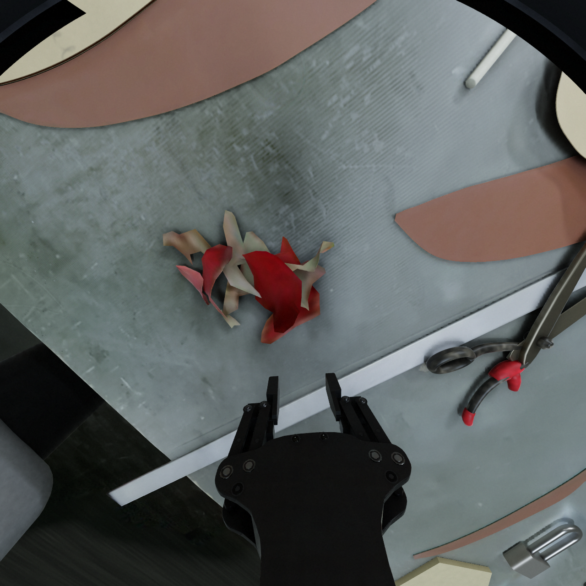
Q: Range to the white cylindrical stick located at 485,62 in mm? Tell me briefly.
A: Maybe 152 mm.
Q: 90 mm: is the surface at 145,257 farther than that from the camera? Answer yes or no.
A: yes
Q: Which is the closer of the two, the long white ruler located at 517,304 or the surface at 55,393? Tell me briefly.
A: The closer one is the long white ruler located at 517,304.
Q: Which one is deeper in the image, the leather offcut located at 281,284 or the surface at 401,375? Tell me briefly.
A: I think the surface at 401,375.
Q: Range to the surface at 49,59 in mm? Tell me briefly.
A: The surface at 49,59 sits about 149 mm away.
Q: How far from the camera would you say the terracotta-pink sheet located at 191,35 is in mm? Tell me briefly.
A: Roughly 148 mm.
Q: What depth does the camera see the surface at 458,62 at in mm? Tell me briefly.
A: About 158 mm from the camera.
